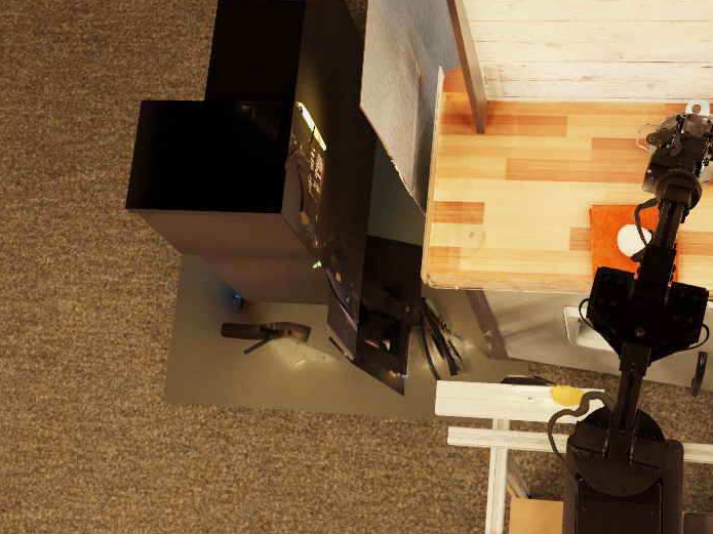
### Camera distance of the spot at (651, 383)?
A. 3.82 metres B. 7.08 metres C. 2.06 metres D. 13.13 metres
C

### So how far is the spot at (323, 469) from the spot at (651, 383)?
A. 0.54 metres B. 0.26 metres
A

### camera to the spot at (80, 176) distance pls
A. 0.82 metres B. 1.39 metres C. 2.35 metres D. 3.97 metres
C

